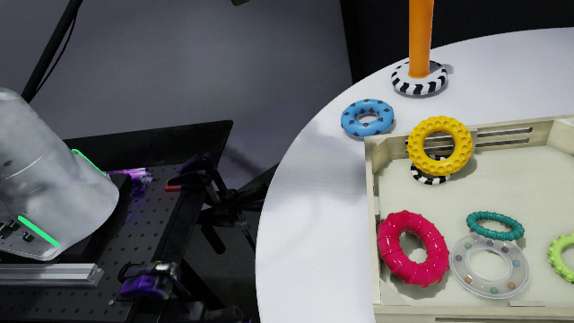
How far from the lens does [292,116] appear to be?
2127 mm

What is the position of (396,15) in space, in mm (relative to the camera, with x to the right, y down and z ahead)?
(548, -726, 1774)

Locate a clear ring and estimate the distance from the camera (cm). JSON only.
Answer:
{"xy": [510, 252], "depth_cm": 41.3}

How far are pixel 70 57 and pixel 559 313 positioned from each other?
1597 millimetres

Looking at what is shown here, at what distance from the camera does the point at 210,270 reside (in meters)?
1.804

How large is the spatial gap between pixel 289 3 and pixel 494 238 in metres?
1.621

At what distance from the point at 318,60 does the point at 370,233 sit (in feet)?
5.667

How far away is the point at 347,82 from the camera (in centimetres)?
224.1

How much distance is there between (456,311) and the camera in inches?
14.09

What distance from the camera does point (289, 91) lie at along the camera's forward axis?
2026 mm

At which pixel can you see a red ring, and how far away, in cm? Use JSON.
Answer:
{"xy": [400, 264], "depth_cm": 40.5}

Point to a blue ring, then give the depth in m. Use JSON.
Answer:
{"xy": [387, 115], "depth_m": 0.630}

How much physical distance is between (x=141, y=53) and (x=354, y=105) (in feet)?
3.828

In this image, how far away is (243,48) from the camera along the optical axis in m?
1.743

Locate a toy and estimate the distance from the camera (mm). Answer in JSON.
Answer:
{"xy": [434, 75], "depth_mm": 679}

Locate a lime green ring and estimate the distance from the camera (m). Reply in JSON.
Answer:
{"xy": [553, 257], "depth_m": 0.405}

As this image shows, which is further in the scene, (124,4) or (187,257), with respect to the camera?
(187,257)

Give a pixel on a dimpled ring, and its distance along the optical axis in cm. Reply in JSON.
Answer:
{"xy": [453, 124], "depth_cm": 50.6}

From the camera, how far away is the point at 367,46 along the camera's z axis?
2099 mm

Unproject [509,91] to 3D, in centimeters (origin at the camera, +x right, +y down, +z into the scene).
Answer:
(39.8, -12.6, 63.5)

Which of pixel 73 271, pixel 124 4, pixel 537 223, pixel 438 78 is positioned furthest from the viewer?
pixel 124 4

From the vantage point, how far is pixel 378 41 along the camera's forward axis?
6.556 feet
